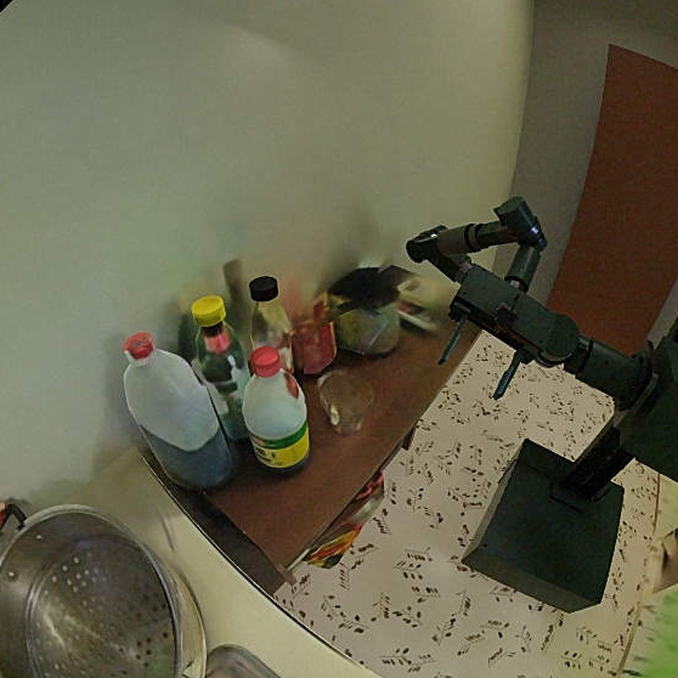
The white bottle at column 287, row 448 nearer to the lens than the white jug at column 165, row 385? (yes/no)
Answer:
No.
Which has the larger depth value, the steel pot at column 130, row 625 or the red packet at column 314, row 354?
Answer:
The red packet is farther.
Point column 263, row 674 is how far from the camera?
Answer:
Around 255 millimeters.
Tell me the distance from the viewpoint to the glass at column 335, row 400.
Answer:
601 millimeters from the camera.
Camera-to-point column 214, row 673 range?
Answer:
249 millimeters, roughly.
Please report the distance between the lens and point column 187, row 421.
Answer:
382 millimeters, roughly.
